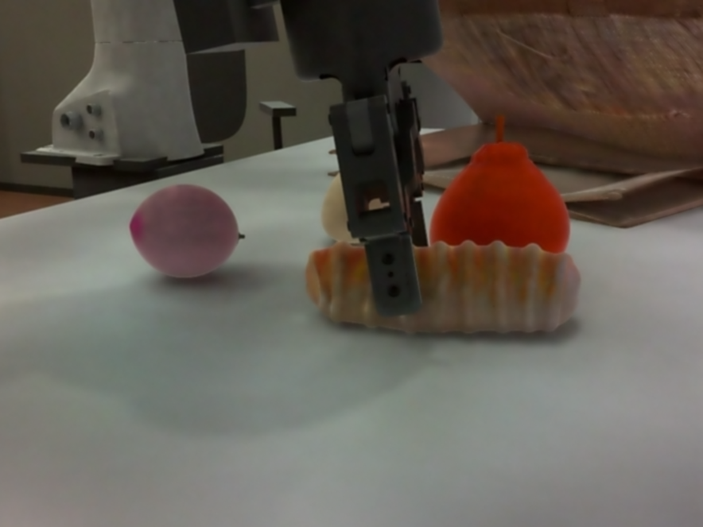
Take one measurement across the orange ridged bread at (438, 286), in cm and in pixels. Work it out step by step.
Actual span ≈ 14.0 cm
Opposite edges: (306, 286), (580, 286)
Apparent span = 580 - 306 = 274 px
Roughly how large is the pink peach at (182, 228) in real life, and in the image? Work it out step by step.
Actual span ≈ 6.2 cm
Opposite edges: (149, 195), (220, 266)
Apparent span = sqrt((220 - 149)^2 + (266 - 195)^2) = 100 px
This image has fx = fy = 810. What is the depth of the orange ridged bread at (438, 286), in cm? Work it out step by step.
Distance from the camera = focal length * actual span / apparent span = 810 * 14.0 / 274 = 41.4 cm
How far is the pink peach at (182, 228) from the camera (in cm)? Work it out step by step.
Distance from the camera = focal length * actual span / apparent span = 810 * 6.2 / 100 = 50.2 cm
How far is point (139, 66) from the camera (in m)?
0.963
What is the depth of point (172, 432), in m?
0.313
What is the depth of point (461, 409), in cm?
32.8
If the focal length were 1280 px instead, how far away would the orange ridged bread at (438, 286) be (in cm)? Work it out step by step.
Distance from the camera = focal length * actual span / apparent span = 1280 * 14.0 / 274 = 65.4 cm
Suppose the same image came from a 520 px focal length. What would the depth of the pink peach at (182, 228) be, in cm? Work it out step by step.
Distance from the camera = focal length * actual span / apparent span = 520 * 6.2 / 100 = 32.2 cm
